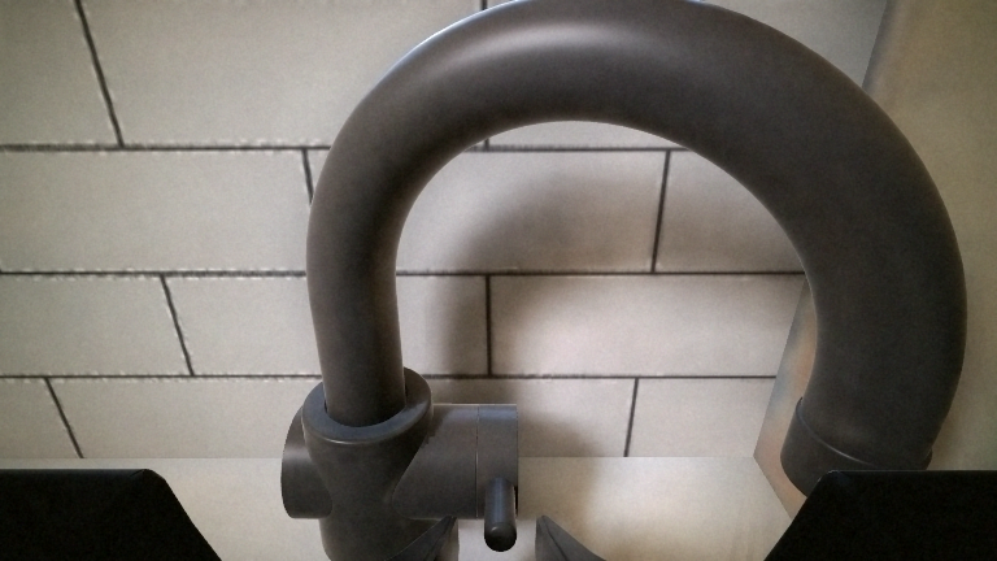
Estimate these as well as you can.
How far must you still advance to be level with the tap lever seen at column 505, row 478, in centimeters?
1.3 cm
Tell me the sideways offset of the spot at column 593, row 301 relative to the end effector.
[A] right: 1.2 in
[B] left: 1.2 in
[A]
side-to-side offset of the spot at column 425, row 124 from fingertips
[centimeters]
left: 1.2 cm
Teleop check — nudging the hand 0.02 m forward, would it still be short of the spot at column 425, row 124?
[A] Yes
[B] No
[B]
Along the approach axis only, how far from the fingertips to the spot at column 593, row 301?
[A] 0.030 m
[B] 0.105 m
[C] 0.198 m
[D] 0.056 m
[D]
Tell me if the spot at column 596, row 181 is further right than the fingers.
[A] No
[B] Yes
[B]
